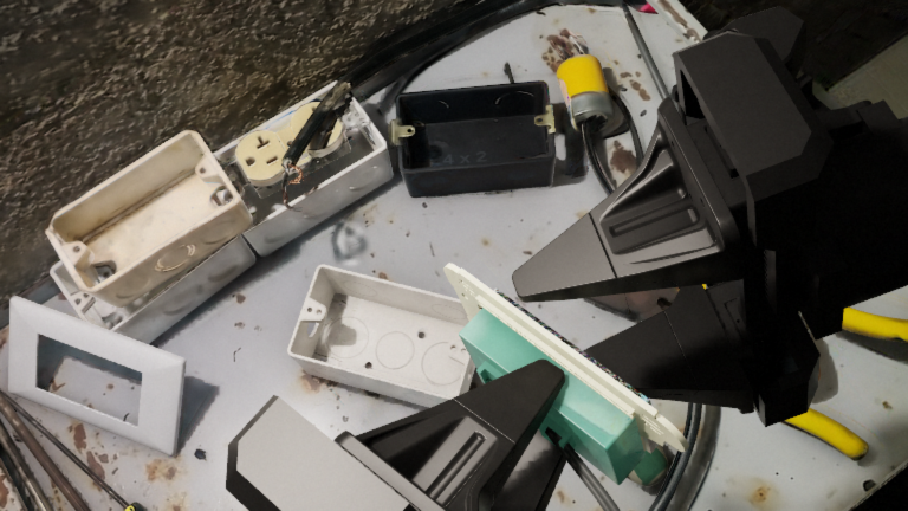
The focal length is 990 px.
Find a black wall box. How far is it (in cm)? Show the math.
Pixel: (514, 150)
Edges: (389, 146), (555, 132)
Size in pixels = sqrt((555 - 389)^2 + (146 - 132)^2) = 167 px
Real size ≈ 10.6 cm
Depth = focal length * real size / size in pixels = 990 * 10.6 / 167 = 62.8 cm
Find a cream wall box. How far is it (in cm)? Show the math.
Pixel: (122, 247)
Edges: (68, 273), (225, 174)
Size in pixels = sqrt((225 - 68)^2 + (273 - 174)^2) = 186 px
Real size ≈ 10.4 cm
Depth = focal length * real size / size in pixels = 990 * 10.4 / 186 = 55.4 cm
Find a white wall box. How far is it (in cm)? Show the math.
Pixel: (343, 336)
Edges: (372, 391), (402, 284)
Size in pixels = sqrt((402 - 372)^2 + (391 - 284)^2) = 111 px
Real size ≈ 7.0 cm
Depth = focal length * real size / size in pixels = 990 * 7.0 / 111 = 62.4 cm
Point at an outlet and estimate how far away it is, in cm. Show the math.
Pixel: (623, 427)
Edges: (446, 264), (637, 465)
Size in pixels = sqrt((637 - 446)^2 + (465 - 264)^2) = 277 px
Real size ≈ 9.8 cm
Depth = focal length * real size / size in pixels = 990 * 9.8 / 277 = 35.0 cm
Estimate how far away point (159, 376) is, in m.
0.58
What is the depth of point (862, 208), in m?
0.33
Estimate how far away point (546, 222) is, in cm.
65.1
